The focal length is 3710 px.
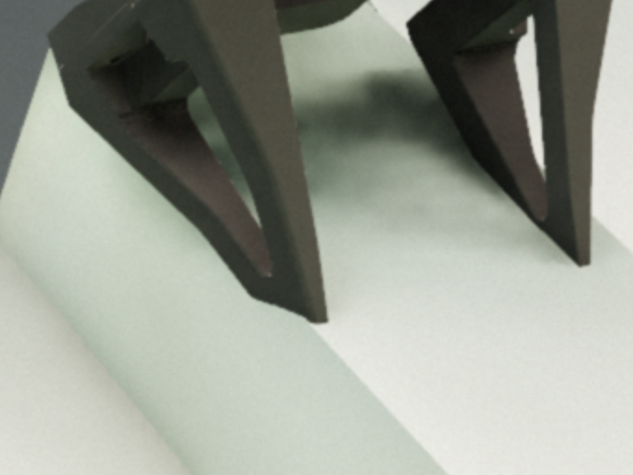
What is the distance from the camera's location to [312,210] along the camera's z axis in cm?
78.8

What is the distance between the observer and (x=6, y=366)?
80.7cm

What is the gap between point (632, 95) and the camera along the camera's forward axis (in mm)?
940

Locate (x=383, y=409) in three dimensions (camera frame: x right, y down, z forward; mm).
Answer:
(13, 34, 732)

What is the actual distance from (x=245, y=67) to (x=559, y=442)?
0.318 ft

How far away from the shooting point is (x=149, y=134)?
77.8cm

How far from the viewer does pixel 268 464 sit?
76.3 centimetres

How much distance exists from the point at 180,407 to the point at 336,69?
9.6cm

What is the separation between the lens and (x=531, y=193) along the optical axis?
802 mm

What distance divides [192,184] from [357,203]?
4.1 cm

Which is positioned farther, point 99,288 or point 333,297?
point 99,288

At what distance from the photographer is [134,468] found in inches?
30.87

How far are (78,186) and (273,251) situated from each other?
0.081m

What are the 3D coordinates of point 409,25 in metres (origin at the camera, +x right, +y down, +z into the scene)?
(0.021, -0.048, 0.835)

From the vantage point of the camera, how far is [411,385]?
0.739 metres

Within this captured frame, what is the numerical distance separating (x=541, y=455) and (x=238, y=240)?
3.29 inches

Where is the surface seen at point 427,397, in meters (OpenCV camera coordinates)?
(0.022, 0.032, 0.736)

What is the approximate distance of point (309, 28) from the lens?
2.694 feet
